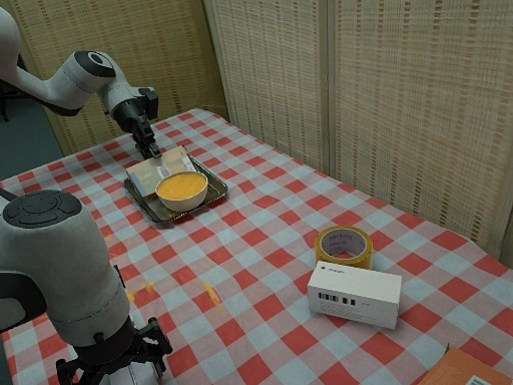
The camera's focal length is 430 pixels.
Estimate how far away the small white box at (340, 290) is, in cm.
64.7
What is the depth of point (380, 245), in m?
0.836
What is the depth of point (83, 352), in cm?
51.7
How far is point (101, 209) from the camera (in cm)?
104.2
